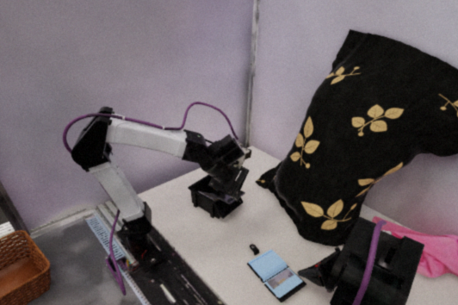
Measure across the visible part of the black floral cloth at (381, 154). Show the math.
Physical size: about 64.7 cm
Edge pixels: (326, 245), (440, 60)
Apparent size = sqrt((440 - 326)^2 + (245 - 60)^2) = 217 px
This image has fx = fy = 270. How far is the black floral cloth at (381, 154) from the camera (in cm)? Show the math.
Distance = focal length * physical size / apparent size = 270 * 64.7 / 217 = 80.5 cm
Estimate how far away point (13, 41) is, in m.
0.68
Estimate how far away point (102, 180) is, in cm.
67.7
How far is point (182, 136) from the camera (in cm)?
68.0
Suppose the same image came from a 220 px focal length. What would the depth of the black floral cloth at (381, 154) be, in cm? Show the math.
Distance = focal length * physical size / apparent size = 220 * 64.7 / 217 = 65.6 cm
